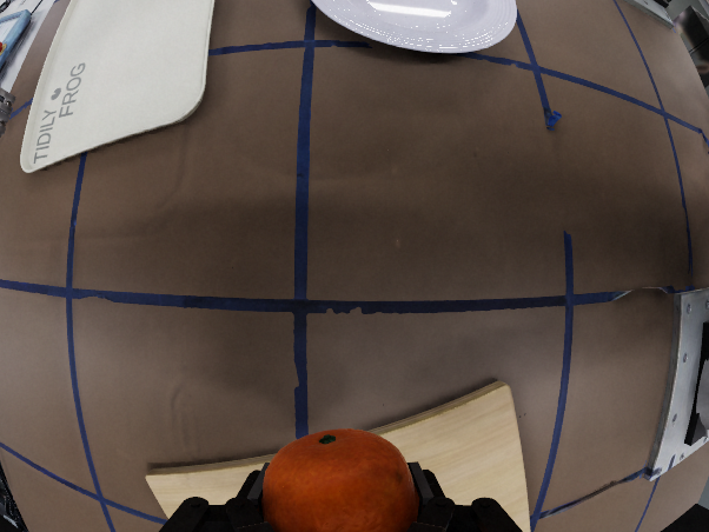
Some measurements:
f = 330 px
Prompt: Which direction, left or right, aligns the end effector with the cream tray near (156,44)?
[1] left
[2] right
Response: [1]

Prompt: if the hand moves 20 centimeters straight ahead, does it still fall short of the cream tray
[1] Yes
[2] No
Response: [2]

